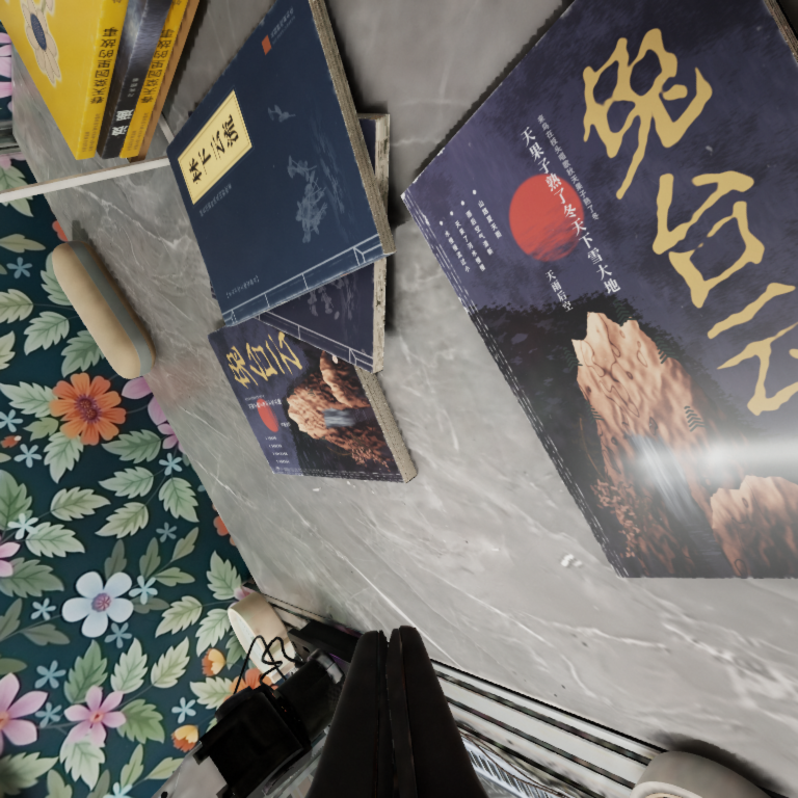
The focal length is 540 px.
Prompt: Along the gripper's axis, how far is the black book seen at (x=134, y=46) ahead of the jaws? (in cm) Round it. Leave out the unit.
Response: 26

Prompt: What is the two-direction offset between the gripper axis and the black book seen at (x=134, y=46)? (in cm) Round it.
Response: left 12, up 11

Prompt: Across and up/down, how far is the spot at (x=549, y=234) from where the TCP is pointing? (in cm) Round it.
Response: right 7, up 4

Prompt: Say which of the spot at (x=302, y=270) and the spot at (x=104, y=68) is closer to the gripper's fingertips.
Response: spot at (x=302, y=270)

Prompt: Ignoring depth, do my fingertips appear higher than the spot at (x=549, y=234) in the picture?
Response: no

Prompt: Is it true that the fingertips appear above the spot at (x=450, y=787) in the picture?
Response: yes

